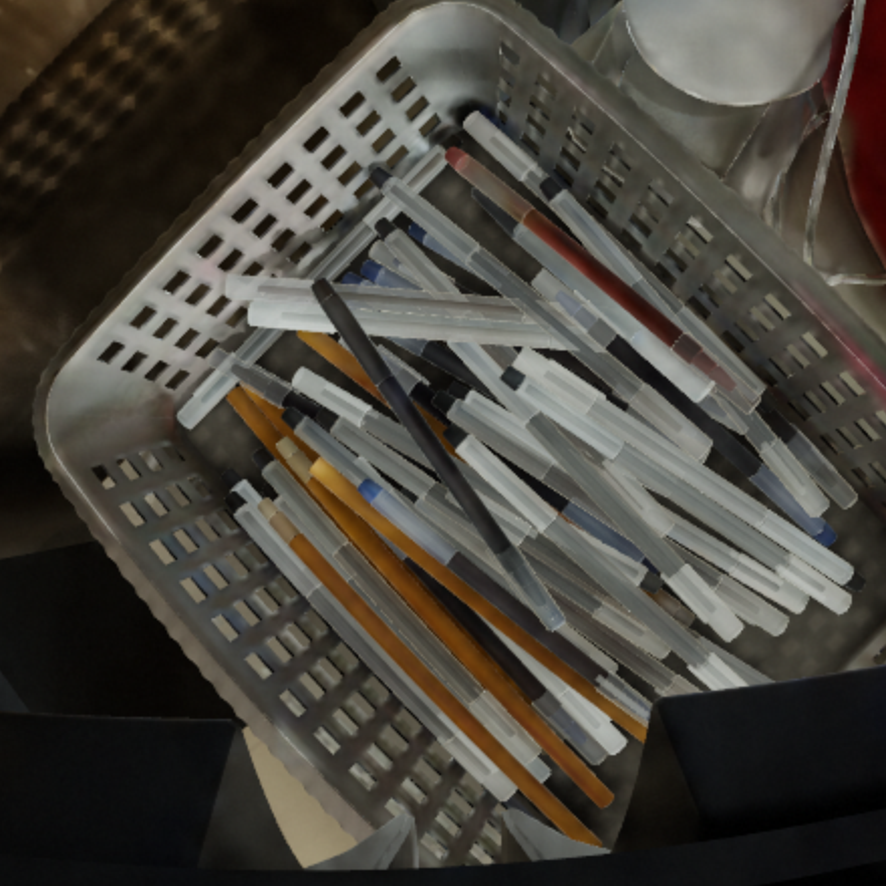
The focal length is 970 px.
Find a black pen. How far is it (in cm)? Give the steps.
Position in the image: (534, 593)
Edge pixels: (318, 280), (555, 628)
Apparent size = √((555 - 318)² + (628 - 280)²) = 421 px
Physical size ≈ 14.1 cm
Distance = focal length × physical size / apparent size = 970 × 14.1 / 421 = 32.5 cm
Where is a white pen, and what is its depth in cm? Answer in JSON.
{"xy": [665, 560], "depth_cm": 31.2}
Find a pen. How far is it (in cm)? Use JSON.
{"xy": [693, 355], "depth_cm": 30.4}
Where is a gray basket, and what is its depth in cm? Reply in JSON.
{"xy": [107, 409], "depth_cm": 32.7}
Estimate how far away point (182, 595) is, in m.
0.295
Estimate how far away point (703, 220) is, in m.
0.282
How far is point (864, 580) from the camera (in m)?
0.315
